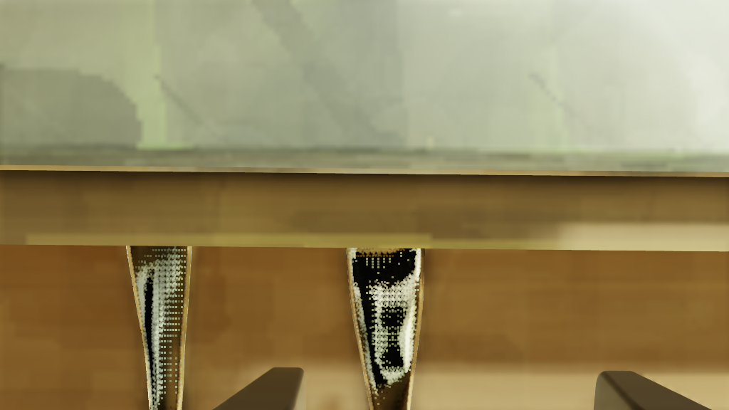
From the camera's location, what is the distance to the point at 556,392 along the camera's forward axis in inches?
10.11

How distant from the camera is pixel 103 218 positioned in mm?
72

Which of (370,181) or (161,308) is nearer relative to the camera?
(370,181)

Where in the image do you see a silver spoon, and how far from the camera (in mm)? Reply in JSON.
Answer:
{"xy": [151, 280], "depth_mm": 253}

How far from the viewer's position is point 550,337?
10.04 inches

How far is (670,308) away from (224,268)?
133 millimetres

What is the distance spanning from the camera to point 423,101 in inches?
2.14

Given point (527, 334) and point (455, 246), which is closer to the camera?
point (455, 246)

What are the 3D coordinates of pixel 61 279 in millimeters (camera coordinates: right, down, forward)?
(-90, 22, 255)

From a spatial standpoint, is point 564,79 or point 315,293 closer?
point 564,79

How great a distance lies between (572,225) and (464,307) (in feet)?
0.611

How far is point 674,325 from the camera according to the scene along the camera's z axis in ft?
0.834

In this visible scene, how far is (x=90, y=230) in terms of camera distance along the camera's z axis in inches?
2.82

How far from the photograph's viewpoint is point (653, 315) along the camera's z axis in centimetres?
25.4

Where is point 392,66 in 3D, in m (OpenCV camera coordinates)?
(0.002, -0.009, 0.054)

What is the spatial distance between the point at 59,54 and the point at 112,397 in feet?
0.731

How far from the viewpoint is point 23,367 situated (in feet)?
0.847

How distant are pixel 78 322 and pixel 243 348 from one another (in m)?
0.050
